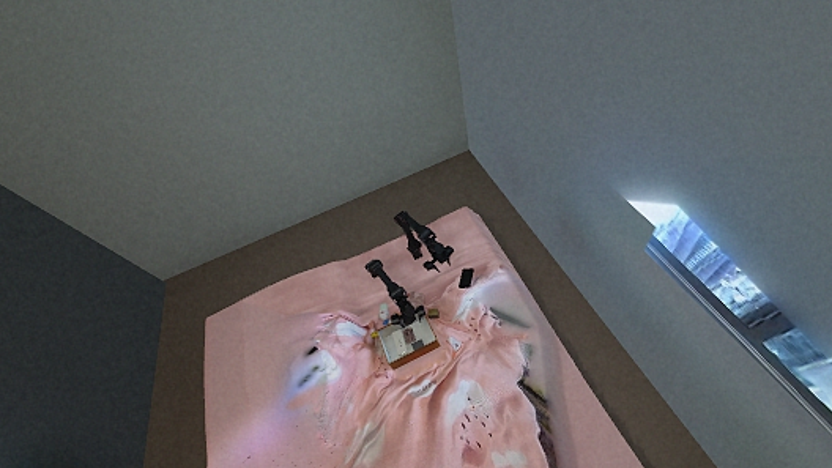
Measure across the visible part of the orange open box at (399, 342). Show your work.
Real size ≈ 30.8 cm
Edge pixels: (382, 351), (431, 327)
Size in pixels = √((431 - 382)² + (351 - 327)²) = 55 px
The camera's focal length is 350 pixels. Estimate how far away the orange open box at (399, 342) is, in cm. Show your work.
Depth = focal length · real size / size in pixels = 350 · 30.8 / 55 = 196.0 cm
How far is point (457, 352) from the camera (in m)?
1.87
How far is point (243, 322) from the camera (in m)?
2.20
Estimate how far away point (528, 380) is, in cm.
172.8
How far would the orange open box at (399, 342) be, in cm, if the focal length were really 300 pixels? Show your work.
Depth = focal length · real size / size in pixels = 300 · 30.8 / 55 = 168.0 cm
